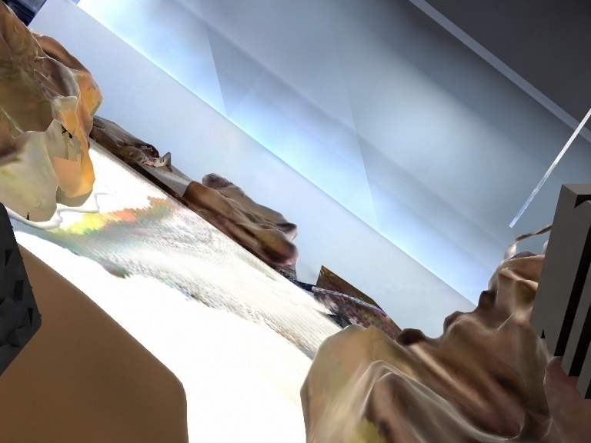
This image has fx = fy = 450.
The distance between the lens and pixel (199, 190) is 1.410 m.
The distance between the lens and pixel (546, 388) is 0.287 m.
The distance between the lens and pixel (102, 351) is 0.251 m.
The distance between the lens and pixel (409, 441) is 0.289 m.
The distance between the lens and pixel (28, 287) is 0.070 m.
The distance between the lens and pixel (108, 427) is 0.207 m.
